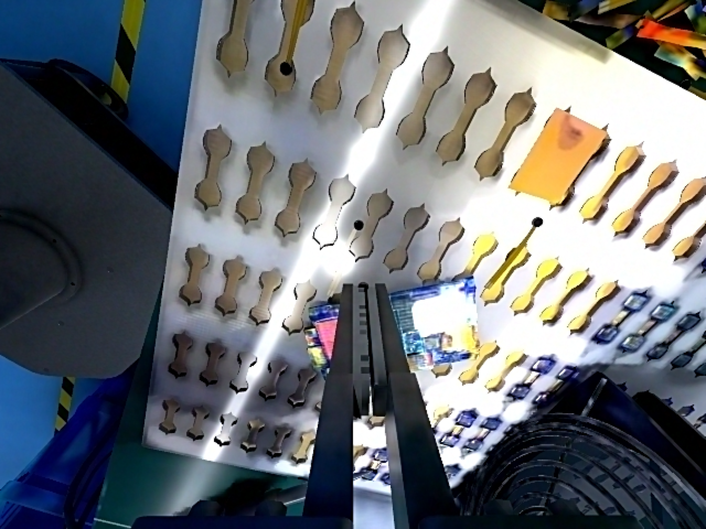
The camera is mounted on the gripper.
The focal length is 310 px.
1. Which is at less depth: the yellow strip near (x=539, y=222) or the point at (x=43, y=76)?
Closer: the yellow strip near (x=539, y=222)
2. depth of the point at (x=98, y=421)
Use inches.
Estimated at 36.7 inches.
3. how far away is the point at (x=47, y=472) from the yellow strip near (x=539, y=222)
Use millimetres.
My estimate is 1217 millimetres.
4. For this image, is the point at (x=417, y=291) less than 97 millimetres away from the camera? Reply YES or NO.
NO
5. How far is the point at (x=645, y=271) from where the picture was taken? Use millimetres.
Estimated at 127 millimetres.
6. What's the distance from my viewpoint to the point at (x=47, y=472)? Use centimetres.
It's roughly 79.2 centimetres from the lens.
